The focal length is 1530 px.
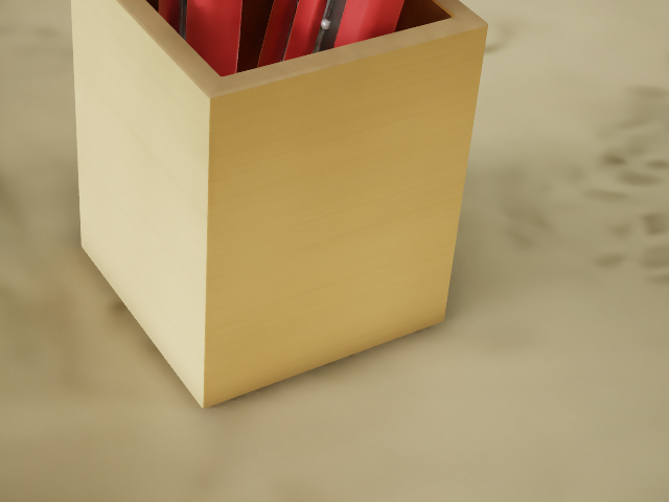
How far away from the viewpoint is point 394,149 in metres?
0.392

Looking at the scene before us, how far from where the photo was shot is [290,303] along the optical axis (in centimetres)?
40.5

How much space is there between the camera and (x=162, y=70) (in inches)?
14.51

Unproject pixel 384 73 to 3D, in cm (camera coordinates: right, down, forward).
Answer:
(1.2, -4.3, 37.5)

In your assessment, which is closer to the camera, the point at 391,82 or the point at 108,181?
the point at 391,82

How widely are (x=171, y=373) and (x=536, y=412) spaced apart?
101 millimetres

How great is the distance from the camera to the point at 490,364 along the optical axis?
0.434m

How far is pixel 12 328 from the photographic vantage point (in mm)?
431

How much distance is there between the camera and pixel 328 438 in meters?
0.406

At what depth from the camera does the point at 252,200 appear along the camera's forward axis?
0.376 m

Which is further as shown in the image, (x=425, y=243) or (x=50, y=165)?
(x=50, y=165)

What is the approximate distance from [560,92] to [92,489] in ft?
0.811

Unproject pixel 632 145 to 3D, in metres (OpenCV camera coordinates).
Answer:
(0.103, -0.036, 0.526)

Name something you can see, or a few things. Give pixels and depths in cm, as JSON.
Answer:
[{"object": "wooden holder box", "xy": [354, 246], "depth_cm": 40.6}]

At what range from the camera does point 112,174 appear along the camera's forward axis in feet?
1.378

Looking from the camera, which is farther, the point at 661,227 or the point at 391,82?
the point at 661,227

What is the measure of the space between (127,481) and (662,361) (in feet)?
0.518

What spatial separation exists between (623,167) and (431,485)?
166 mm
